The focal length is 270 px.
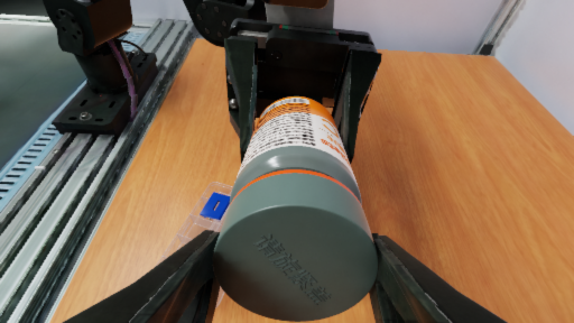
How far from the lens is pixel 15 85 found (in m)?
0.474

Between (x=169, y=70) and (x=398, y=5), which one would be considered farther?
(x=398, y=5)

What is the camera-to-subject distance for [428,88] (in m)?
0.536

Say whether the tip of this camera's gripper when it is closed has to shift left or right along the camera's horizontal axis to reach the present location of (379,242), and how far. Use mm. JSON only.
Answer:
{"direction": "right", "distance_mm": 26}

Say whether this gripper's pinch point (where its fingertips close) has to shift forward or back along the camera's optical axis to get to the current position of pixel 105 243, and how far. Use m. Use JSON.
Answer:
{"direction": "forward", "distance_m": 0.200}

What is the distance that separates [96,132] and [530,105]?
0.745 meters

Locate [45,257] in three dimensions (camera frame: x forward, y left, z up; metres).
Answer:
(0.288, 0.254, -0.101)

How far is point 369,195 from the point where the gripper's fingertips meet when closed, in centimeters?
28.2

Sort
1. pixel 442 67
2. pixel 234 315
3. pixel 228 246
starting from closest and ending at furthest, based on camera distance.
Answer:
pixel 228 246, pixel 234 315, pixel 442 67

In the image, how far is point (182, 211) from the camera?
32.5 cm

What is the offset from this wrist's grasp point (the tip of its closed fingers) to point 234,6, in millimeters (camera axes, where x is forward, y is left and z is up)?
(150, 49, 168)

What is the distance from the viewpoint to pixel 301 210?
72 millimetres

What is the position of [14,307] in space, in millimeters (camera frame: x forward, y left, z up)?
(256, 255, -137)

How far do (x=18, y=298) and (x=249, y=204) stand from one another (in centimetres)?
32.8

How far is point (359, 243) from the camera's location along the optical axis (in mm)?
77

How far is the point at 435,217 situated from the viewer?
1.116ft

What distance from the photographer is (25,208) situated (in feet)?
1.033

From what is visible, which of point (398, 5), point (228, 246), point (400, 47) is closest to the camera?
point (228, 246)

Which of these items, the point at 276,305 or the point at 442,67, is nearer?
the point at 276,305

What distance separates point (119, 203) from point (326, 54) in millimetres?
295

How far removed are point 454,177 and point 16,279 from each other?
51.9 centimetres

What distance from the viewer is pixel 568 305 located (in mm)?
279

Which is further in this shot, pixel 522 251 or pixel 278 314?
pixel 522 251

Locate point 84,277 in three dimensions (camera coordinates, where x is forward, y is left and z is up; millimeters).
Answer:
(270, 200, -114)

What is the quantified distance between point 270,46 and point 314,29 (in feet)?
0.108

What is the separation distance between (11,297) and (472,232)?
485 mm

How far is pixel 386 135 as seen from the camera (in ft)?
1.433
